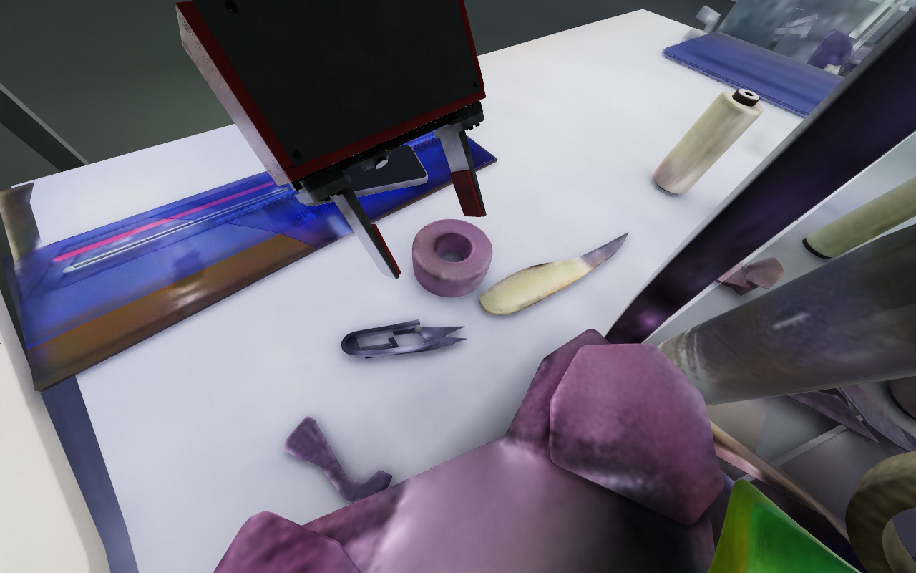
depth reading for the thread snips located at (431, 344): 0.256 m
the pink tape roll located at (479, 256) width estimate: 0.079 m
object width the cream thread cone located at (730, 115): 0.055 m
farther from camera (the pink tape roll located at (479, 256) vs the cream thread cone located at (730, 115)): the cream thread cone
